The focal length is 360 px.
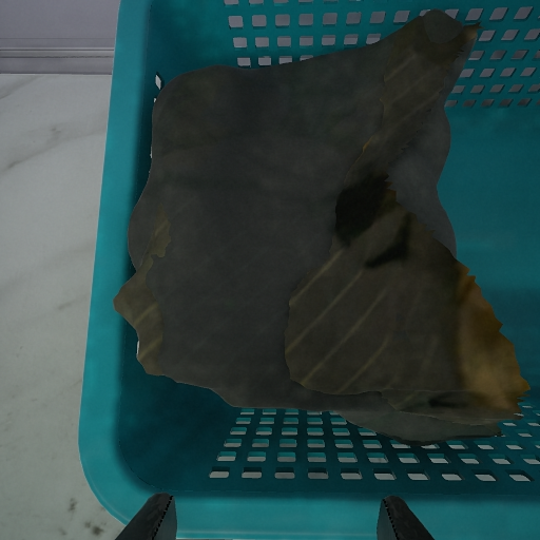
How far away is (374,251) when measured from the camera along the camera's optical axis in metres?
0.128

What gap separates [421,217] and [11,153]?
0.965 feet

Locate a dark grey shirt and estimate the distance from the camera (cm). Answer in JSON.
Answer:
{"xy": [268, 263], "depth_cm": 13.2}

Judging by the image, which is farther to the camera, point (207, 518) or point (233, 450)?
point (233, 450)

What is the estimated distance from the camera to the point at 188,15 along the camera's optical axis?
0.636 feet

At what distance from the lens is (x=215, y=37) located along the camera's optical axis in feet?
0.682

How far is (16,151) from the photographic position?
0.274m

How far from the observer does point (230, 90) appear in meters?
0.166

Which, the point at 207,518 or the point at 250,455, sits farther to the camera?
the point at 250,455

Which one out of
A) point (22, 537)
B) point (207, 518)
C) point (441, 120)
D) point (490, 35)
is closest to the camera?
point (207, 518)

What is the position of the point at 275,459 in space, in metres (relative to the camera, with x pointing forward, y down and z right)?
(0.155, 0.081, 0.002)

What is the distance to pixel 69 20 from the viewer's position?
0.294 m

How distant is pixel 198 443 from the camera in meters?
0.167

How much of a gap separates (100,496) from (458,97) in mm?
296

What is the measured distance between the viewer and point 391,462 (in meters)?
0.152

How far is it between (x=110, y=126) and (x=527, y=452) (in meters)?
0.233

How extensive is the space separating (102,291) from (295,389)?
8.6 centimetres

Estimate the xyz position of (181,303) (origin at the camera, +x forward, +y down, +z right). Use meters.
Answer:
(0.120, 0.011, -0.029)
